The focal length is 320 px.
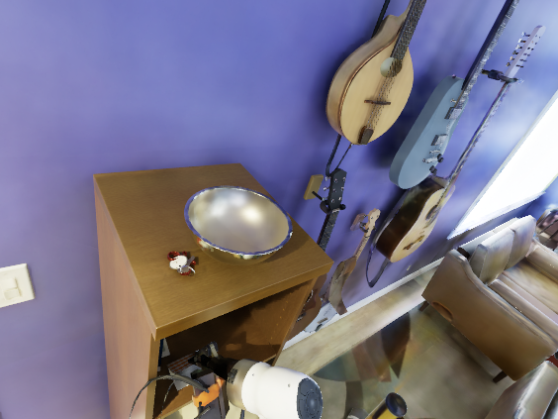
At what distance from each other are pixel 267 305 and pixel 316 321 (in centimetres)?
109.3

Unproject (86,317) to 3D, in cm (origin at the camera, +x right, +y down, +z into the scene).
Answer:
(-57.2, 32.1, 94.9)

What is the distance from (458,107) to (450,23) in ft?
0.93

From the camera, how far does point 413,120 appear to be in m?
1.32

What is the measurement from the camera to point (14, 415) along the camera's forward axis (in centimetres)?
103.3

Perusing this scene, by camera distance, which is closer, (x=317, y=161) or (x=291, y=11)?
(x=291, y=11)

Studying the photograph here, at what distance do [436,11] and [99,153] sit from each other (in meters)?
1.08

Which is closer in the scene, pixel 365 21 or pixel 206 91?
pixel 206 91

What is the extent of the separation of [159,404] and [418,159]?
44.33 inches

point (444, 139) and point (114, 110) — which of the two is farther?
point (444, 139)

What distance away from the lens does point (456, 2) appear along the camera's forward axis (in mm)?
1030

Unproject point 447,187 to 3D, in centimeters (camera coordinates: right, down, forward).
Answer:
(80.6, -10.4, 149.3)

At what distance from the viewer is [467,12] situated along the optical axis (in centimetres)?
109.3

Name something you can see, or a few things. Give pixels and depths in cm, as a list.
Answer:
- metal bowl (231, 227): 65.8 cm
- electric guitar (443, 111): 110.5 cm
- keys (176, 263): 54.1 cm
- acoustic guitar (325, 238): 117.3 cm
- mandolin (381, 76): 86.0 cm
- big guitar (397, 241): 158.6 cm

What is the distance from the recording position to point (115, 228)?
0.58 meters

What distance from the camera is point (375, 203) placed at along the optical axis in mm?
1606

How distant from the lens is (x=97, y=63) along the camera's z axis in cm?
58.0

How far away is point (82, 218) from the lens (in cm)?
74.9
